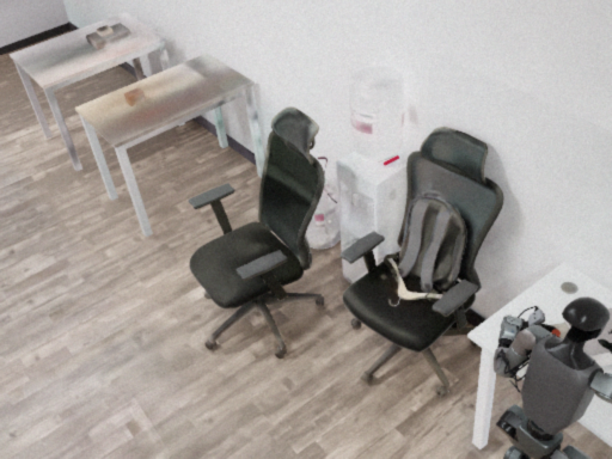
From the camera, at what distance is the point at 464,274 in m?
3.286

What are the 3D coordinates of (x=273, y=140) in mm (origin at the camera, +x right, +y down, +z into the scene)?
(-171, -462, 3572)

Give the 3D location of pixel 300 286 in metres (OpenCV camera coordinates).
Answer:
(-0.032, 0.333, 4.030)

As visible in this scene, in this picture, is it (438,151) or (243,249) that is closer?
(438,151)

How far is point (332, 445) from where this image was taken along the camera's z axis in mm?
3226

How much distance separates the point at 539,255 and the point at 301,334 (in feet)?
4.415

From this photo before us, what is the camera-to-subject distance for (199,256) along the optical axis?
3655 millimetres

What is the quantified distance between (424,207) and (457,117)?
1.415 feet

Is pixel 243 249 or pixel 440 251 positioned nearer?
pixel 440 251

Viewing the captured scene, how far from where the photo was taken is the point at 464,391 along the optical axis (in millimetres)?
3391

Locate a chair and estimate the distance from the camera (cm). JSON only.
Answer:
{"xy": [286, 202], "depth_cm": 352.6}

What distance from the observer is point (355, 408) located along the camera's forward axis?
3.369m

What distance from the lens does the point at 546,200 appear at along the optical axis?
2887 mm

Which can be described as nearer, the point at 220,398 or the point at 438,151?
the point at 438,151

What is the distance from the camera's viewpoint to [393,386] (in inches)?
135.67

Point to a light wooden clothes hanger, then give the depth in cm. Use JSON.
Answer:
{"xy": [412, 297], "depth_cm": 325.8}

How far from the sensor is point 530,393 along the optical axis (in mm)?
2266

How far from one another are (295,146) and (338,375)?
118.7 centimetres

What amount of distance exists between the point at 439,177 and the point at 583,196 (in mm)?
687
